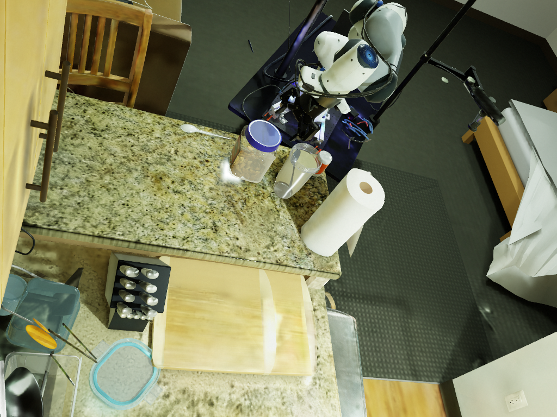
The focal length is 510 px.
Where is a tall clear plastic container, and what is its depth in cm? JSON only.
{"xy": [289, 177], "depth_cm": 158.9}
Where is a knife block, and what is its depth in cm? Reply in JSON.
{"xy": [142, 295], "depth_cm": 116.4}
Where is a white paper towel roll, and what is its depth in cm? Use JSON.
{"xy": [340, 216], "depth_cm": 146.1}
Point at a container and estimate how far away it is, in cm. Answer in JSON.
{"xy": [250, 170], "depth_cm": 161.4}
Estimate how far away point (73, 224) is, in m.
1.328
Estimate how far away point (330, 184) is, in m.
3.281
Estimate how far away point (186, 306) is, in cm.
142.9
